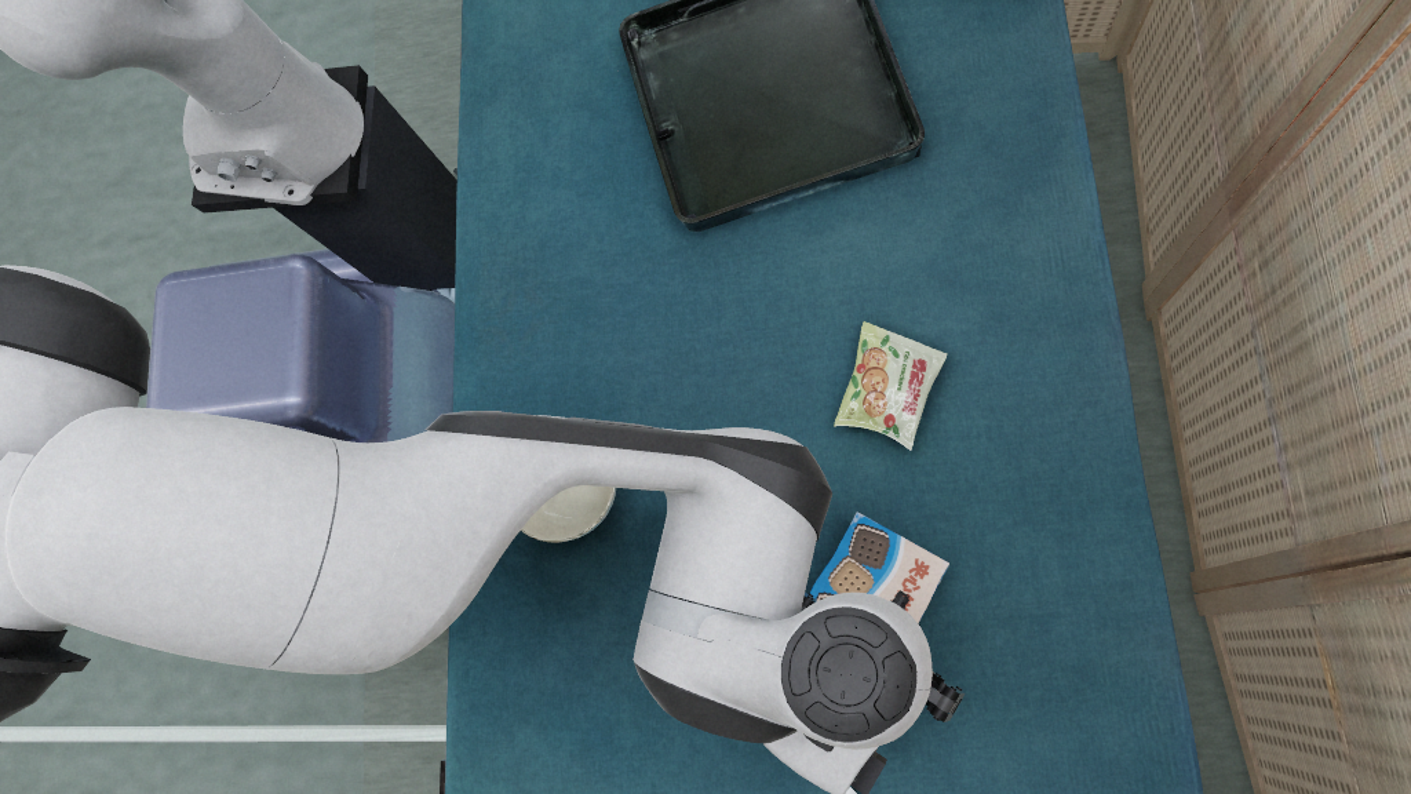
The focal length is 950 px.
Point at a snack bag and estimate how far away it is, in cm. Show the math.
Position in the image: (889, 407)
Edge pixels: (874, 430), (905, 337)
Apparent size = √((905 - 874)² + (430 - 337)²) = 98 px
Physical size ≈ 10.1 cm
Distance from the camera = focal length × physical size / apparent size = 950 × 10.1 / 98 = 97.9 cm
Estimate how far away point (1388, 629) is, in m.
1.011
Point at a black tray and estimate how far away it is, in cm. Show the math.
Position in the image: (736, 83)
Edge pixels: (647, 128), (891, 46)
Apparent size = √((891 - 647)² + (128 - 46)²) = 257 px
Physical size ≈ 28.9 cm
Distance from the camera = focal length × physical size / apparent size = 950 × 28.9 / 257 = 106.8 cm
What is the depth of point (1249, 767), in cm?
145.3
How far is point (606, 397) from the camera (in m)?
1.030
